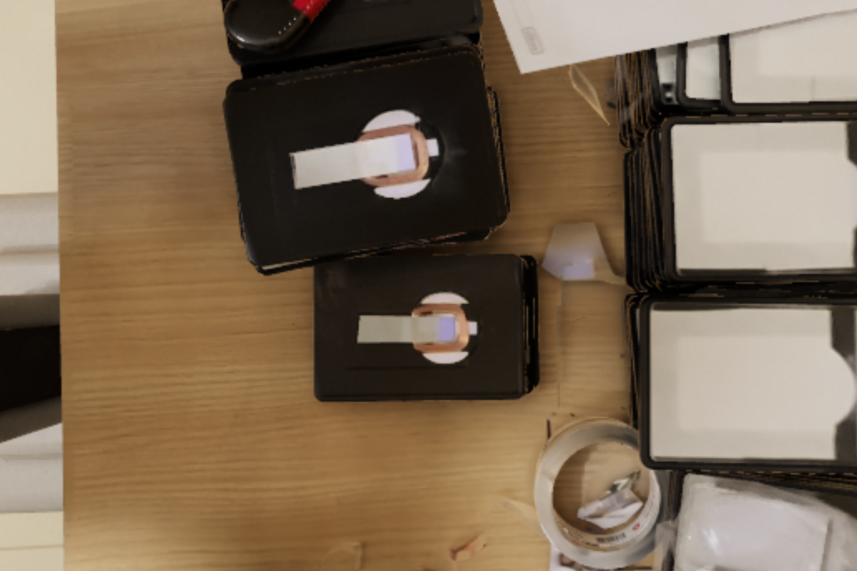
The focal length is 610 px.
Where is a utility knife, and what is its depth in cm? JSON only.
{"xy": [269, 25], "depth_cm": 34.9}
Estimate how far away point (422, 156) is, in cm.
34.9
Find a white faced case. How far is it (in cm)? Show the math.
Position in the image: (703, 359)
Endpoints: (770, 472), (773, 295)
Size in the image = sqrt((773 - 770)^2 + (472 - 295)^2) = 177 px
Real size ≈ 10.3 cm
Distance = focal length * real size / size in the image = 610 * 10.3 / 177 = 35.5 cm
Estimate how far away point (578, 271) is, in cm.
46.5
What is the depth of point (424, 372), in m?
0.44
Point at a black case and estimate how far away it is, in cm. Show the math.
Position in the image: (454, 128)
Endpoints: (234, 181), (494, 137)
Size in the image = sqrt((494 - 234)^2 + (181 - 137)^2) = 264 px
Real size ≈ 15.1 cm
Distance = focal length * real size / size in the image = 610 * 15.1 / 264 = 34.9 cm
